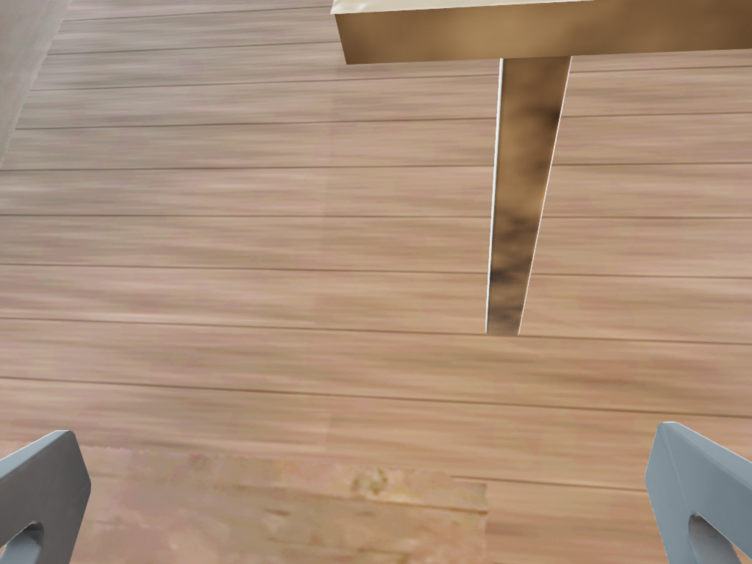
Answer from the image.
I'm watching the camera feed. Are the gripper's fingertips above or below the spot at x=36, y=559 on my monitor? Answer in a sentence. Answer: In the 2D image, the gripper's fingertips are above the spot at x=36, y=559.
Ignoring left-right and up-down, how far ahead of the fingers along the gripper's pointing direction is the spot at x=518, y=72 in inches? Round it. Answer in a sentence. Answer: Measured along the approach axis, the fingertips are short of the spot at x=518, y=72 by 15 in.
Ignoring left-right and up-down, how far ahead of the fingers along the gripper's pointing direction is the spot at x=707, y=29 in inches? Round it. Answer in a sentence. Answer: Measured along the approach axis, the fingertips are short of the spot at x=707, y=29 by 7 in.
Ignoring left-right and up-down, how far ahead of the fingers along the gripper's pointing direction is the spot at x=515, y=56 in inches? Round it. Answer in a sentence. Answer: Measured along the approach axis, the fingertips are short of the spot at x=515, y=56 by 8 in.
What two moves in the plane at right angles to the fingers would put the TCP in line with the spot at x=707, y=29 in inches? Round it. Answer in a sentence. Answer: To point right at the spot at x=707, y=29, I need to shift 5 in right and 2 in up.
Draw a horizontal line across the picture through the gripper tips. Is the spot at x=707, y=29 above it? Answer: Yes.
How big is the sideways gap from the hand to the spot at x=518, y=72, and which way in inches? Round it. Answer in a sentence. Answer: The left/right gap between the gripper fingers and the spot at x=518, y=72 measures 4 in right.
